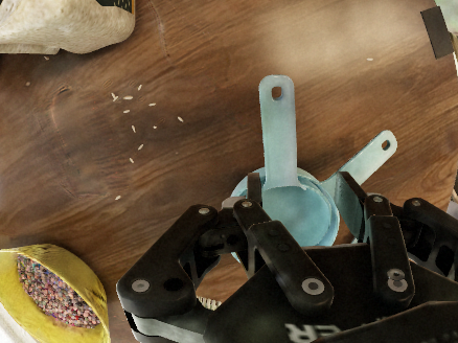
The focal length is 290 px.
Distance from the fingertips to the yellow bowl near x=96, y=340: 13 inches.
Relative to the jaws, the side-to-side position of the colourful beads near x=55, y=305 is 11 inches left.
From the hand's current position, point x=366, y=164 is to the right.
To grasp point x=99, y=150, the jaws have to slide left.
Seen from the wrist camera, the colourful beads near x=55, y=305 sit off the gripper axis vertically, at 8 inches down.
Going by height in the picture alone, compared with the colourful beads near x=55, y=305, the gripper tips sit higher.
